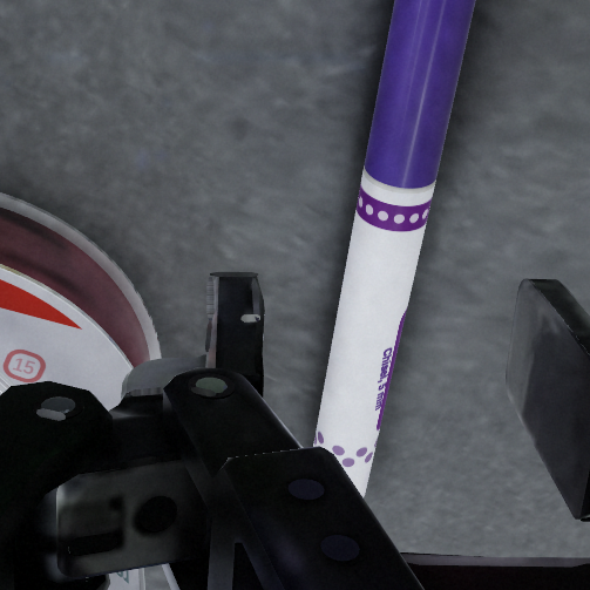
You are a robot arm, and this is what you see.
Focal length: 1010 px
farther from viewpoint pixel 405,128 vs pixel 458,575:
Pixel 405,128.
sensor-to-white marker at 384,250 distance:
20.3 cm.
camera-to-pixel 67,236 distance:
21.2 cm.
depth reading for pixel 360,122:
20.3 cm.
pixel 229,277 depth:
16.5 cm.
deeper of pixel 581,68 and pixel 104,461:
Pixel 581,68.
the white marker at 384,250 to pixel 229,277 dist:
4.8 cm.
